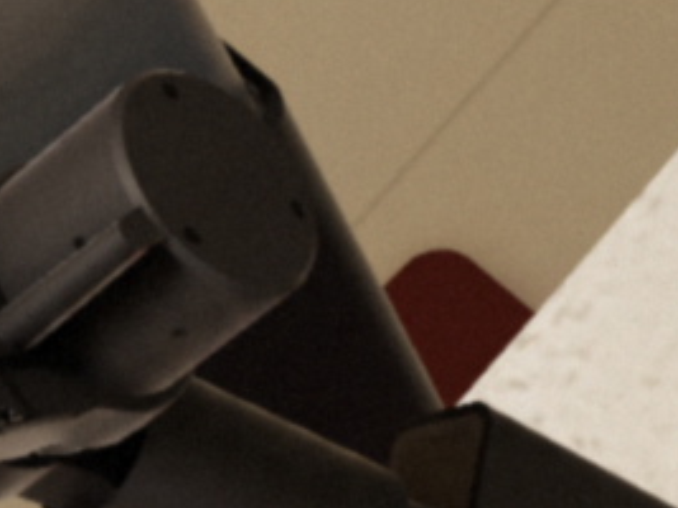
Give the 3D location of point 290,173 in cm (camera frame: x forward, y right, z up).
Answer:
(76.2, -1.1, 1.8)

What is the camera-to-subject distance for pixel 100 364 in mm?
744

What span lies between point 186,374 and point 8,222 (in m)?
0.059

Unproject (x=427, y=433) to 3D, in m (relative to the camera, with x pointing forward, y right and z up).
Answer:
(0.890, 0.024, -0.048)

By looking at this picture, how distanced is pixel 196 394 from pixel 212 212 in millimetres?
90

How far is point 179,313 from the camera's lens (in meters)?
0.731

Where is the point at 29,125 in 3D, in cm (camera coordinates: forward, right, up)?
(117.8, -10.9, 4.5)

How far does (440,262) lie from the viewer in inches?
81.96

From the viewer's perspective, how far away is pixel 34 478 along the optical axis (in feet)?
2.588

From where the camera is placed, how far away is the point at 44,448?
0.769 m

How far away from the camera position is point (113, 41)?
1.183 meters

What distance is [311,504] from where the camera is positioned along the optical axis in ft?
2.701

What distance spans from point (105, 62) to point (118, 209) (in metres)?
0.470

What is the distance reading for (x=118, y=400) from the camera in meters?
0.753

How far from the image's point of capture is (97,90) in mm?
1194
